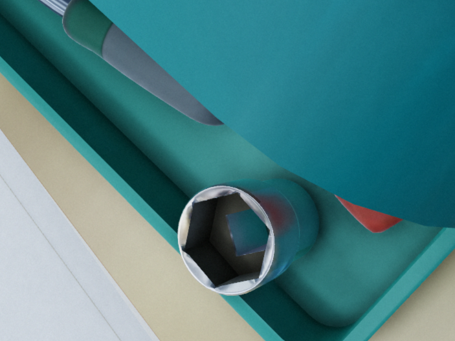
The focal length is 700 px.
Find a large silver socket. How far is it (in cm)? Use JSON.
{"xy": [230, 246], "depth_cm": 20.9}
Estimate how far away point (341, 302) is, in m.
0.222
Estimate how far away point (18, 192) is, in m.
1.242
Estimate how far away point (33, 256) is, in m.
1.242
